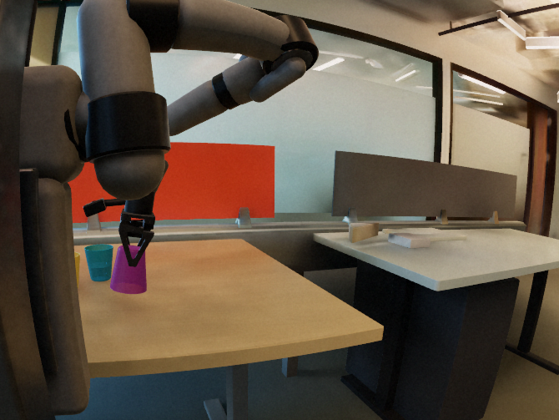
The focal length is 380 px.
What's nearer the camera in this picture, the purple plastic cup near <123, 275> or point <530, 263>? That's the purple plastic cup near <123, 275>.
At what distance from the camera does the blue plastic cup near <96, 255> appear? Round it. Depth: 0.85 m.
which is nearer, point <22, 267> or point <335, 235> Point <22, 267> is in front.
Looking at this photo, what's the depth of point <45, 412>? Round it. About 0.28 m.
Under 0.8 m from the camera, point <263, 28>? Yes.
